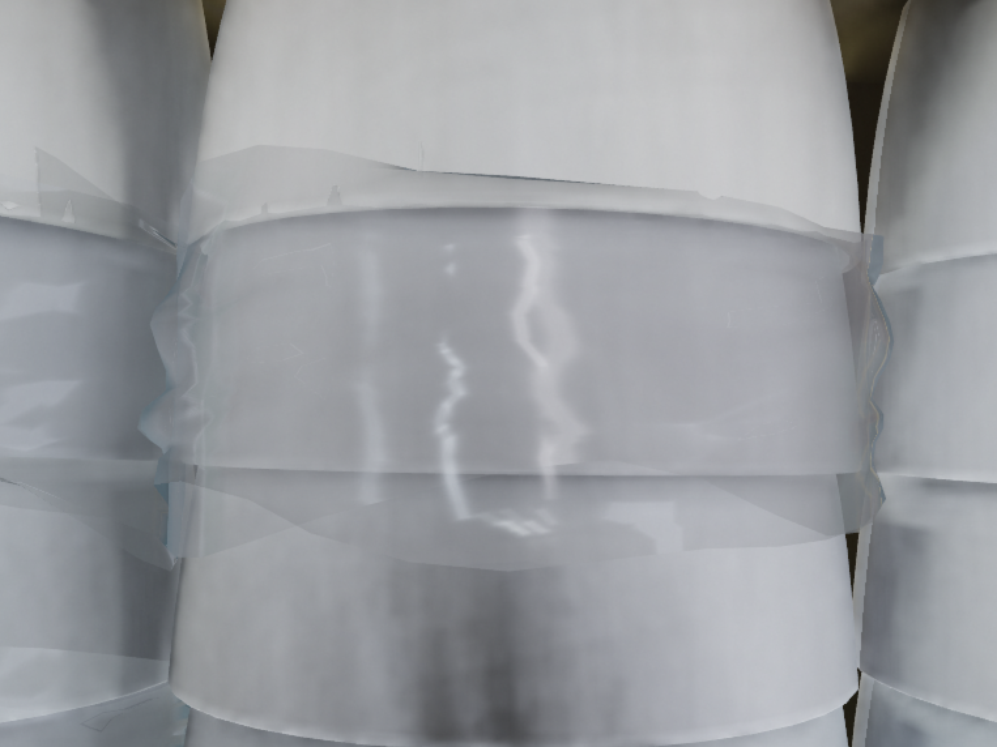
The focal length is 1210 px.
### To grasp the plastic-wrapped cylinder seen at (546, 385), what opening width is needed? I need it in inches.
1.9

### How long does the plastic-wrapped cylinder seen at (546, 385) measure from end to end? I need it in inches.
4.3

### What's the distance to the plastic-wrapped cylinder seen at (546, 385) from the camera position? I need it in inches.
5.8

